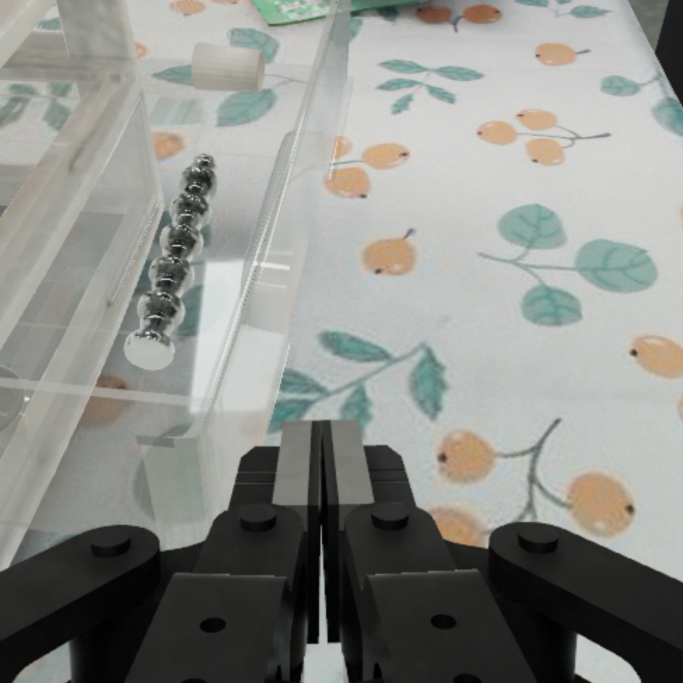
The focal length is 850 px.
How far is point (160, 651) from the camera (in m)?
0.077
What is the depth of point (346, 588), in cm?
11.1
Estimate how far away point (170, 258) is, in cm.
21.6
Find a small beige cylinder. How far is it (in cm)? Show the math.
Position in the image: (220, 67)
Opposite edges: (191, 65), (264, 69)
Size in pixels = √((264 - 191)² + (69 - 65)²) = 73 px
True size ≈ 2.5 cm
Depth = focal length × true size / size in pixels = 850 × 2.5 / 73 = 29.1 cm
